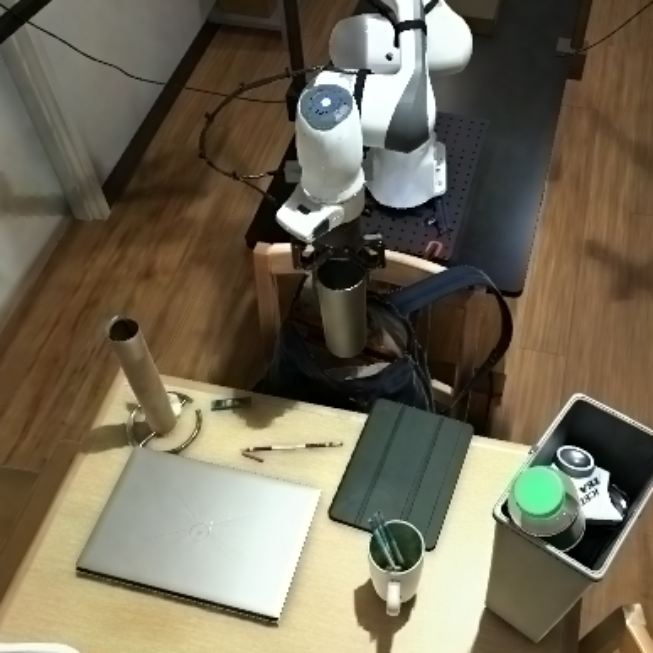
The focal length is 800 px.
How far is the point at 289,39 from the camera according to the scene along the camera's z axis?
6.288 ft

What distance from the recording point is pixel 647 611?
195.1 centimetres

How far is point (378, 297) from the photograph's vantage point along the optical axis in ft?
4.938

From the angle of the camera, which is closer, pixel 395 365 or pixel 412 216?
pixel 395 365

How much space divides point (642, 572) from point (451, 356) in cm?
83.6

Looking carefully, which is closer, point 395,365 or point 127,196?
point 395,365

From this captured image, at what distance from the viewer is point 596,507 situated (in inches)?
40.51

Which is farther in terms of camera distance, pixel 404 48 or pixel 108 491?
pixel 108 491

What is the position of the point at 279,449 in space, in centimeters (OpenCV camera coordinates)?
(-8.3, 22.0, 143.9)

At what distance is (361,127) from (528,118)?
0.953 meters

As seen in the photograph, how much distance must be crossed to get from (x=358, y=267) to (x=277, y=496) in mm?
411

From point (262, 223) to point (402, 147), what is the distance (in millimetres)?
694

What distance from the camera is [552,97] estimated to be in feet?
6.448

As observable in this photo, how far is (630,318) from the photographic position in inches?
98.93

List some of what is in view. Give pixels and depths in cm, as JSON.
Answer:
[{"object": "laptop", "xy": [203, 535], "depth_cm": 133.2}, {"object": "wooden chair", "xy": [626, 630], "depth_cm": 111.3}, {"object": "dark green tablet case", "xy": [407, 466], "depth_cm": 138.9}]

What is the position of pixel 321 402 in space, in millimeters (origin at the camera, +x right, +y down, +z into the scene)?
(-8, 143, 1511)

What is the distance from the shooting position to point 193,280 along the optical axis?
8.953ft

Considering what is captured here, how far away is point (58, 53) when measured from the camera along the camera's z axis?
2519 mm
